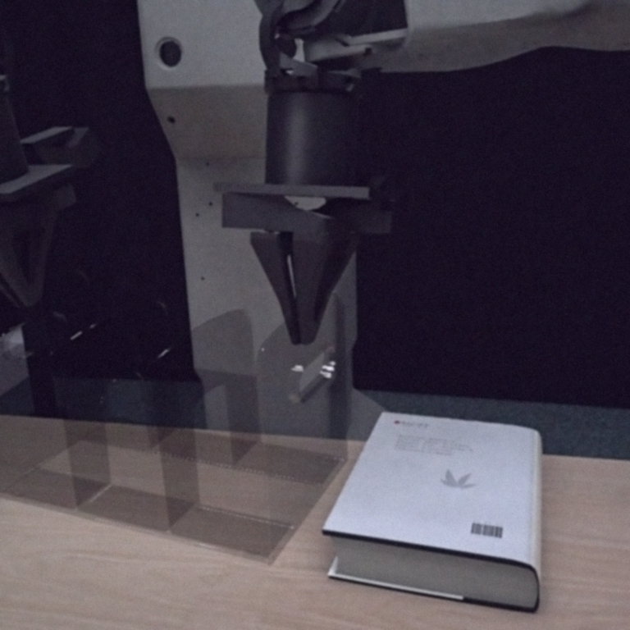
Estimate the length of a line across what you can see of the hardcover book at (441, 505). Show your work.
True size ≈ 15.1 cm
Edges: (342, 490), (541, 522)
Size in pixels = √((541 − 342)² + (522 − 490)²) = 202 px
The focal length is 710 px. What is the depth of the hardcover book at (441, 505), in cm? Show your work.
Depth = focal length × true size ÷ size in pixels = 710 × 15.1 ÷ 202 = 53.1 cm
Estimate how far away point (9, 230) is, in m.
0.500
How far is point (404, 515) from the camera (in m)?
0.527
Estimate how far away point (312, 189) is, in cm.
41.5
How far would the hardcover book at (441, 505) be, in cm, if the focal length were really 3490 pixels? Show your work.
Depth = focal length × true size ÷ size in pixels = 3490 × 15.1 ÷ 202 = 260.9 cm
